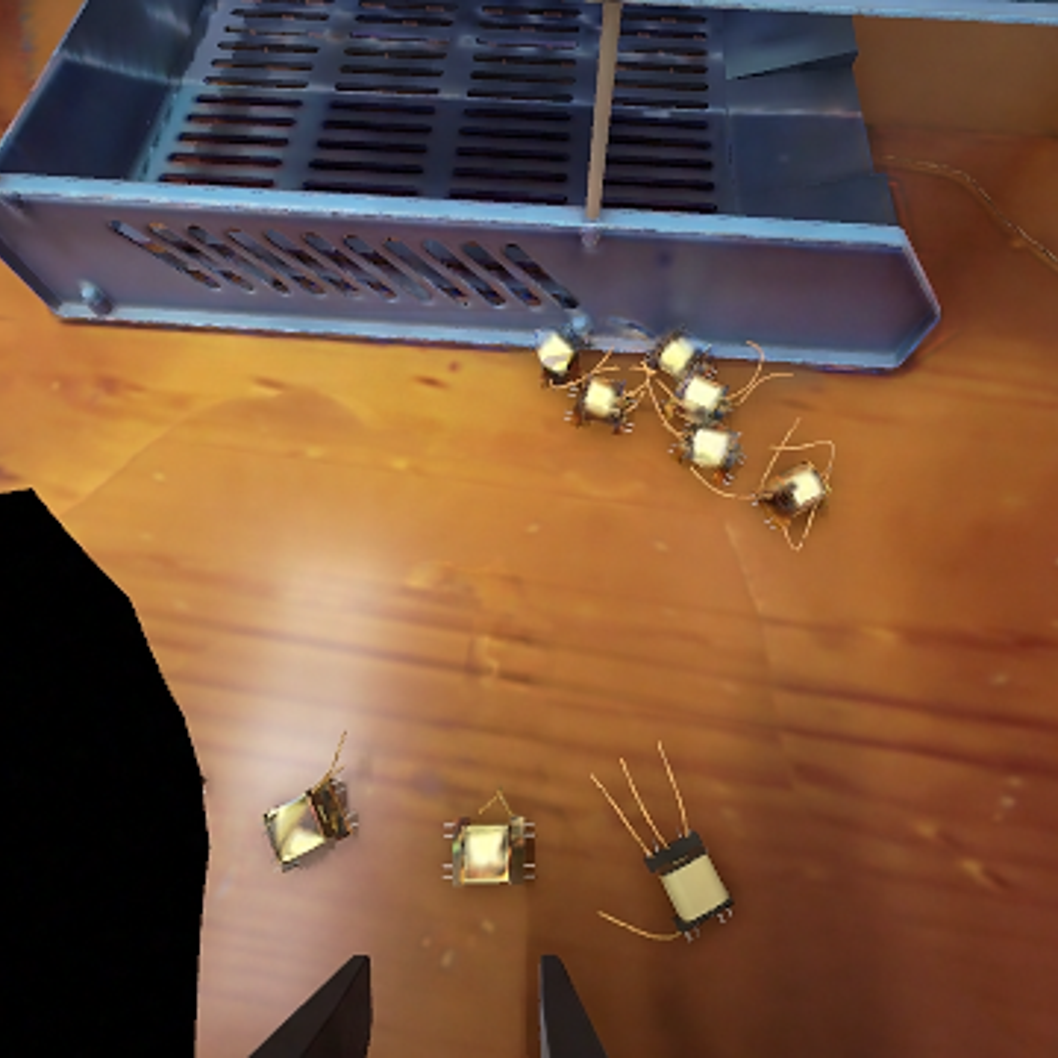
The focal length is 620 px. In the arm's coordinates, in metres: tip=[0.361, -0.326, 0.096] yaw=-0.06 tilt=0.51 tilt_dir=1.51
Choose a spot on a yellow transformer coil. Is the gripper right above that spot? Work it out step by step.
Yellow transformer coil: pixel (689, 877)
Going straight down, the gripper lands at: (484, 908)
Error right in the picture ≈ 0.054 m
Error up in the picture ≈ 0.010 m
Picture right, in the arm's axes = (cos(yaw), sin(yaw)) = (cos(-0.06), sin(-0.06)) = (0.998, -0.060)
Picture up, in the arm's axes = (-sin(yaw), cos(yaw)) = (0.060, 0.998)
Move = error right × picture right + error up × picture up = 0.054 × (0.998, -0.060) + 0.010 × (0.060, 0.998) = (0.054, 0.007) m
New position = tip + move = (0.361, -0.326) + (0.054, 0.007) = (0.415, -0.319) m
Length of the move = √(0.054² + 0.007²) = 0.054 m
Lined up (within 0.02 m)? 0.054 ≥ 0.02, so no
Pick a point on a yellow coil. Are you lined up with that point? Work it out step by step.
Yellow coil: pixel (777, 501)
Going straight down, the gripper lands at: (484, 908)
Error right in the picture ≈ 0.097 m
Error up in the picture ≈ 0.123 m
Picture right, in the arm's axes = (cos(yaw), sin(yaw)) = (cos(-0.06), sin(-0.06)) = (0.998, -0.060)
Picture up, in the arm's axes = (-sin(yaw), cos(yaw)) = (0.060, 0.998)
Move = error right × picture right + error up × picture up = 0.097 × (0.998, -0.060) + 0.123 × (0.060, 0.998) = (0.104, 0.117) m
New position = tip + move = (0.361, -0.326) + (0.104, 0.117) = (0.465, -0.209) m
Length of the move = √(0.104² + 0.117²) = 0.157 m
Lined up (within 0.02 m)? 0.157 ≥ 0.02, so no
